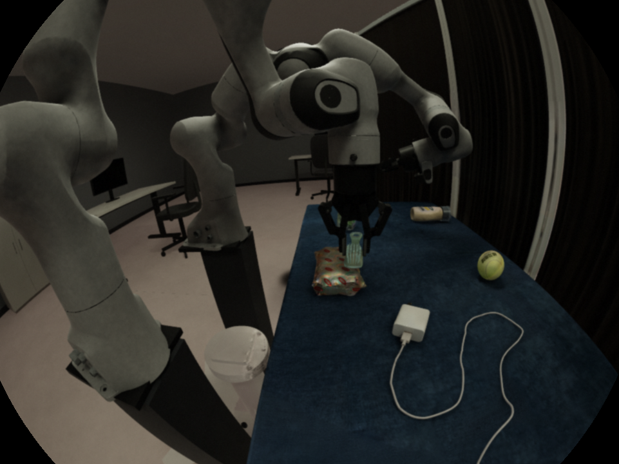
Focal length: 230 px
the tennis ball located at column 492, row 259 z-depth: 38.4 cm
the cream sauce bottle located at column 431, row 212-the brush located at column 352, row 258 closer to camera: the brush
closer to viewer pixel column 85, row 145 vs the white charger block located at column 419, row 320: pixel column 85, row 145
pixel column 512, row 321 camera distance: 28.3 cm
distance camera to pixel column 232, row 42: 26.2 cm
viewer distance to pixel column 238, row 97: 47.3 cm
